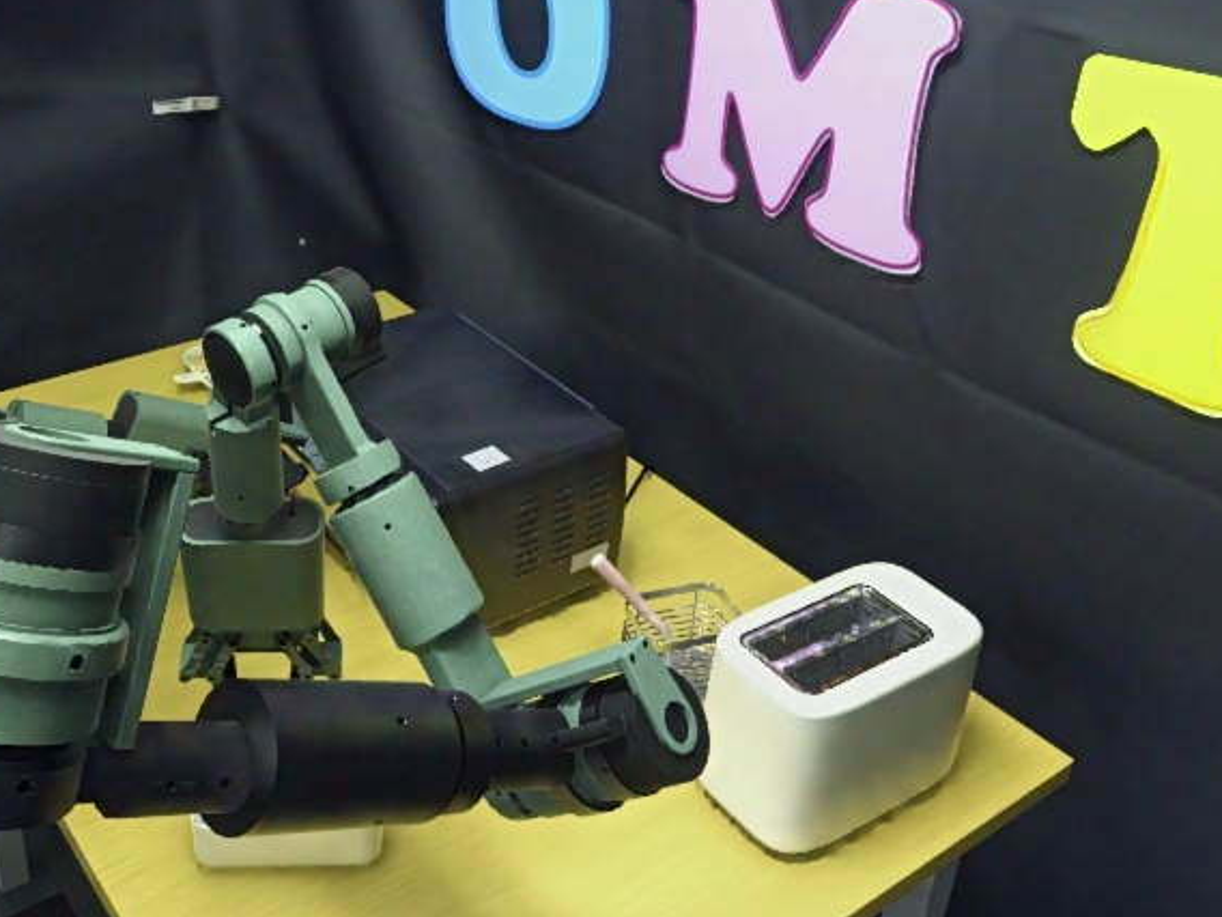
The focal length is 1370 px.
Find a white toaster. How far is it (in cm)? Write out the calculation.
Pixel: (816, 672)
Endpoints: (781, 597), (896, 804)
Size in pixels = √((896 − 781)² + (804 − 597)²) = 237 px
Actual size ≈ 20.0 cm
Distance from the camera = focal length × actual size ÷ size in pixels = 1370 × 20.0 ÷ 237 = 115.6 cm
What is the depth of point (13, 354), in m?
2.332
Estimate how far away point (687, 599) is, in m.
1.455
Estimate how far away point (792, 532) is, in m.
1.729
